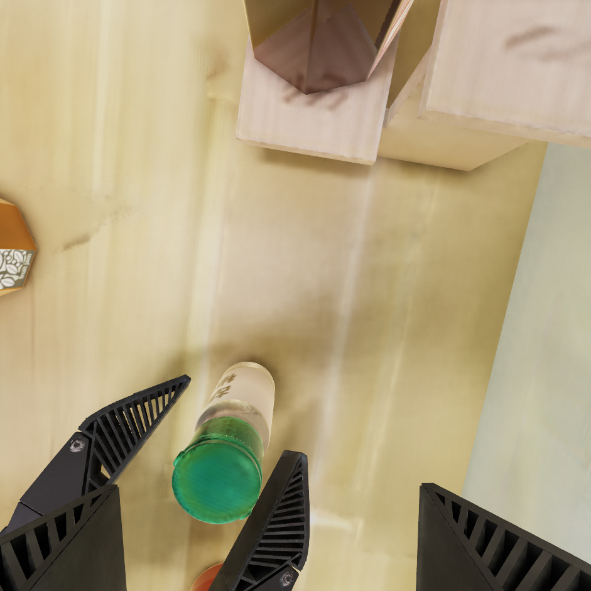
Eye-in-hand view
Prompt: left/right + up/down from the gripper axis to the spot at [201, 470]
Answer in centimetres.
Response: The alignment correction needed for the spot at [201, 470] in gripper coordinates is 2.9 cm to the left and 1.6 cm down.

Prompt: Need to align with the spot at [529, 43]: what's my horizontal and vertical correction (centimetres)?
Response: Shift it 7.5 cm to the right and 12.4 cm up.

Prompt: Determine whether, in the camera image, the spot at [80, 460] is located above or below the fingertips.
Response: The spot at [80, 460] appears above the fingertips in the camera image.

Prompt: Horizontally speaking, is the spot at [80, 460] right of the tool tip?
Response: no

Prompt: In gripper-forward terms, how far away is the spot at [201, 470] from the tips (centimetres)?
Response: Approx. 4.9 cm.

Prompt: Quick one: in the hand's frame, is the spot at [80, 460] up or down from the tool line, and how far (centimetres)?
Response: The up/down offset of the spot at [80, 460] from the tool axis, in gripper coordinates, is 1.7 cm down.

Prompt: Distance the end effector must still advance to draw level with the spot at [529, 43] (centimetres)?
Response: Approx. 3.8 cm.

